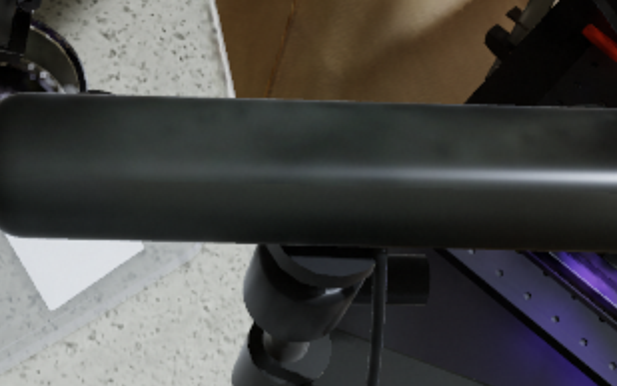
Camera-wise, pixel column 164, row 1 or pixel column 222, row 149, which is closer?
Pixel column 222, row 149.

Camera-wise, pixel column 182, row 347 or pixel column 348, row 193, which is closer?
Pixel column 348, row 193.

Camera-wise, pixel column 184, row 213 or pixel column 374, row 327, which is closer?
Pixel column 184, row 213.

